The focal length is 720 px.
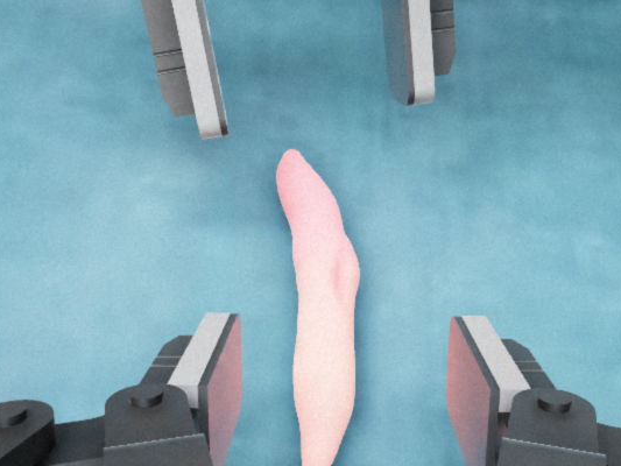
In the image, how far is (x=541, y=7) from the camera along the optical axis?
0.856 ft

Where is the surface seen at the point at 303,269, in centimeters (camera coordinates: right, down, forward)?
(-0.2, 1.0, 19.6)

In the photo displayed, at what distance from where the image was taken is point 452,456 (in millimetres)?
186

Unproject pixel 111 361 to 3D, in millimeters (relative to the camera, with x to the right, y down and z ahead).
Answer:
(-55, 35, 200)

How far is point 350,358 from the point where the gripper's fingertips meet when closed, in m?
0.037

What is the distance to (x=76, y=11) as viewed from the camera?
0.263 meters

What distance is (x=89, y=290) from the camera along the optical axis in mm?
210

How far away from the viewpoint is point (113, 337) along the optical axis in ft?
0.666

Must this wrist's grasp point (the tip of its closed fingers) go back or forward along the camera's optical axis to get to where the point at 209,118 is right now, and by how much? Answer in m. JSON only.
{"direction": "forward", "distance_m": 0.020}

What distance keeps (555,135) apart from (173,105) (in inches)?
5.07

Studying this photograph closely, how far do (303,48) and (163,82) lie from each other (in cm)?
9.4

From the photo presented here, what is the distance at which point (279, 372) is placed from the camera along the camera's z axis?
0.648 feet

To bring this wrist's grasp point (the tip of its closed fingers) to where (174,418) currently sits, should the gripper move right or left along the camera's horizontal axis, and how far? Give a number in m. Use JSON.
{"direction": "left", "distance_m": 0.027}

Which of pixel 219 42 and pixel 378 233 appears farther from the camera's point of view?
pixel 219 42

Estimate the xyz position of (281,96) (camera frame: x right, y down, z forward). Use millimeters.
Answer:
(-10, -46, 243)

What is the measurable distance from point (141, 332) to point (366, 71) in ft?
0.379

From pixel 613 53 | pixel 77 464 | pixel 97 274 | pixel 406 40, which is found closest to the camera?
pixel 77 464

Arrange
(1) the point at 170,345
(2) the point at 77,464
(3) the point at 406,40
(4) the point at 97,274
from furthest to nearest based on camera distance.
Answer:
(4) the point at 97,274 → (3) the point at 406,40 → (1) the point at 170,345 → (2) the point at 77,464

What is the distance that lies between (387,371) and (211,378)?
87mm

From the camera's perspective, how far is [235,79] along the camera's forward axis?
247 millimetres

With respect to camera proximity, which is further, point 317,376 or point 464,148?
point 464,148

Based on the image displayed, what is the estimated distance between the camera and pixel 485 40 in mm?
254

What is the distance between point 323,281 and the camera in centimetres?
19.2

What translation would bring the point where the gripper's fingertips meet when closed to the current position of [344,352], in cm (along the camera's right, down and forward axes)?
(0.2, 0.3, 3.6)

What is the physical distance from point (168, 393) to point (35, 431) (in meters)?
0.020

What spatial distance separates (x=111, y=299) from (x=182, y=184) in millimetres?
43

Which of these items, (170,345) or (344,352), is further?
(344,352)
